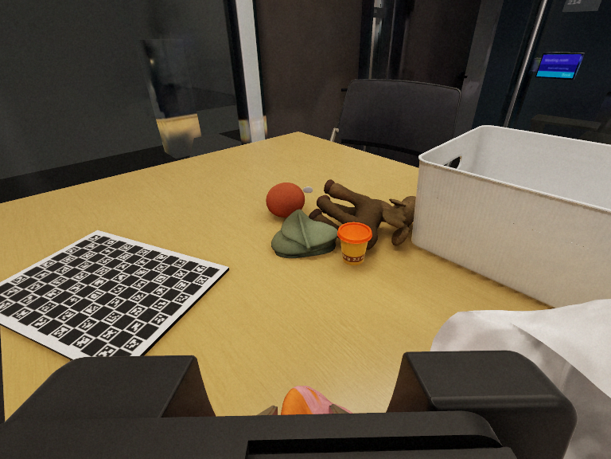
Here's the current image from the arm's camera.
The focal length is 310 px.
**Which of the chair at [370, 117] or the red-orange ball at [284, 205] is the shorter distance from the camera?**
The red-orange ball

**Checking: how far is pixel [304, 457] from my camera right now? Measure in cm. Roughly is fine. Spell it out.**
Three centimetres

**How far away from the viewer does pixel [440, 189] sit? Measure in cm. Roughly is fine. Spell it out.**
Forty-seven centimetres

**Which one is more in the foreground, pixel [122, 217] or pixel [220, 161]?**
Pixel [122, 217]

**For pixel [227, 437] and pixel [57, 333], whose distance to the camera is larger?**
Pixel [57, 333]

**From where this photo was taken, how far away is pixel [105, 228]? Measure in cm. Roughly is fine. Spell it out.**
Sixty-five centimetres

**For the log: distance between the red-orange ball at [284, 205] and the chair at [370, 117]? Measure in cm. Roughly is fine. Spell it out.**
Eighty-nine centimetres

